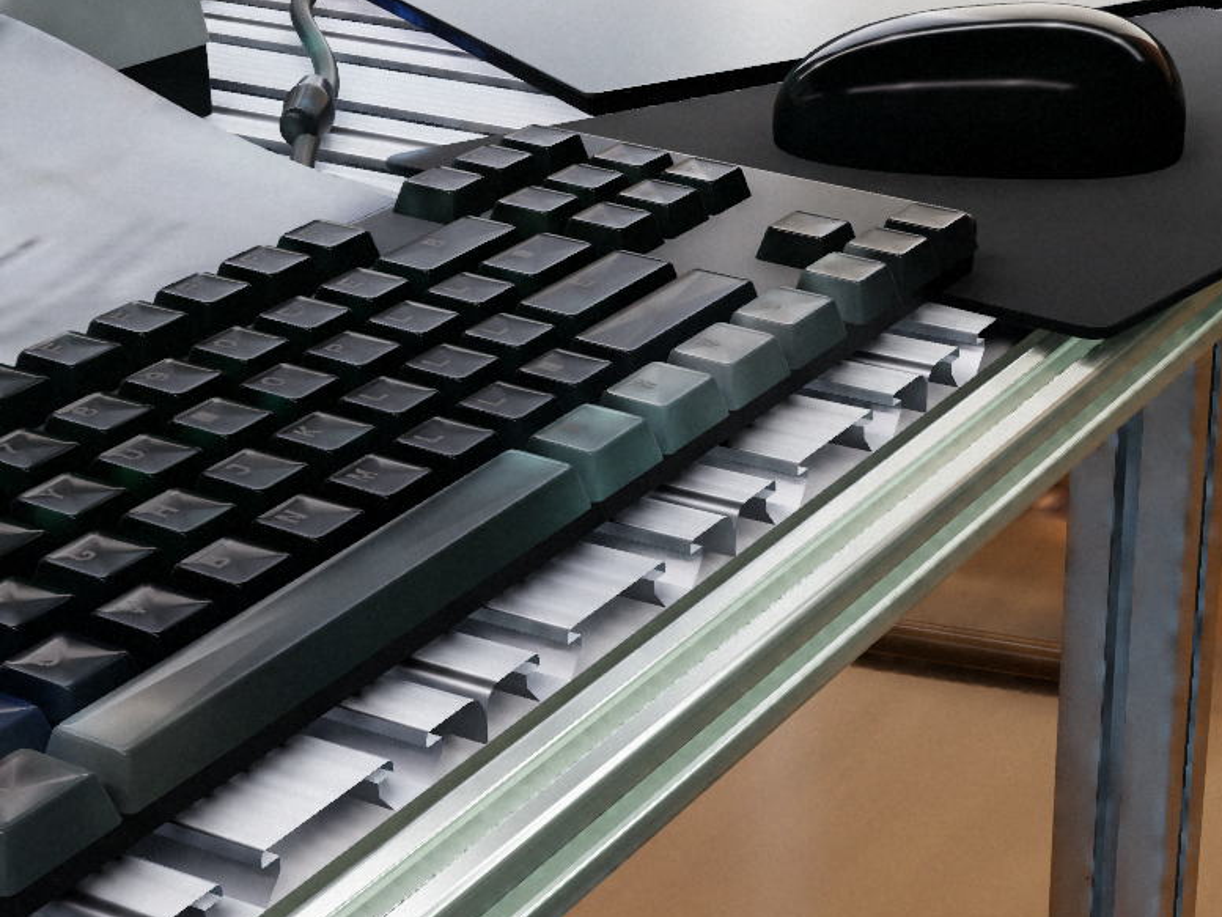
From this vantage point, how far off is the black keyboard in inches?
17.6 inches
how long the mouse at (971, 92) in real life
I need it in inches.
4.0 inches
